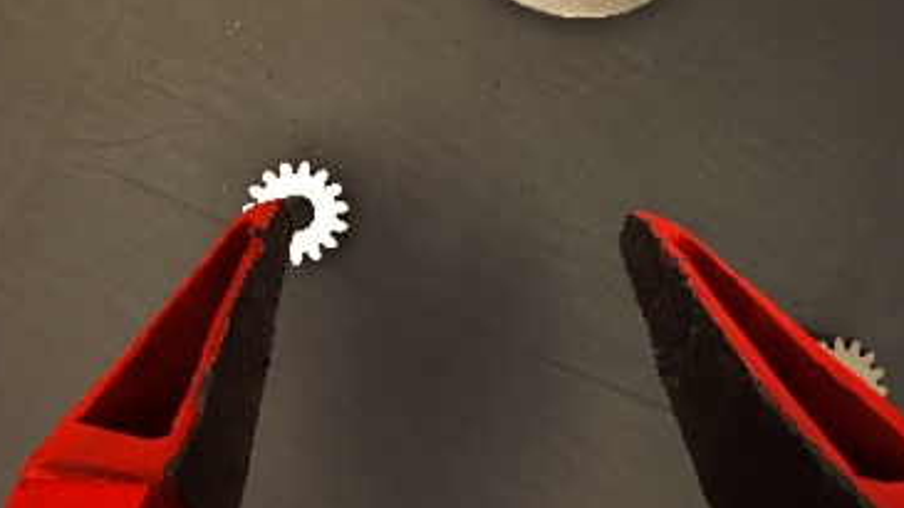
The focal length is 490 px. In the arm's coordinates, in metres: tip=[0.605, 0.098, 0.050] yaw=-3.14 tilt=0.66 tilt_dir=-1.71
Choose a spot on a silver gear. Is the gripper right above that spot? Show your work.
Silver gear: at (300, 251)
Where the gripper would land: (410, 233)
Error right in the picture ≈ -0.046 m
Error up in the picture ≈ -0.009 m
Picture right, in the arm's axes = (cos(yaw), sin(yaw)) = (cos(-3.14), sin(-3.14)) = (-1.000, -0.002)
Picture up, in the arm's axes = (-sin(yaw), cos(yaw)) = (0.002, -1.000)
Move = error right * picture right + error up * picture up = -0.046 * (-1.000, -0.002) + (-0.009) * (0.002, -1.000) = (0.046, 0.009) m
Goal = tip + move = (0.605, 0.098) + (0.046, 0.009) = (0.651, 0.107) m
Distance to move = sqrt(0.046^2 + 0.009^2) = 0.047 m
Lined up (within 0.02 m)? 0.047 >= 0.02, so no
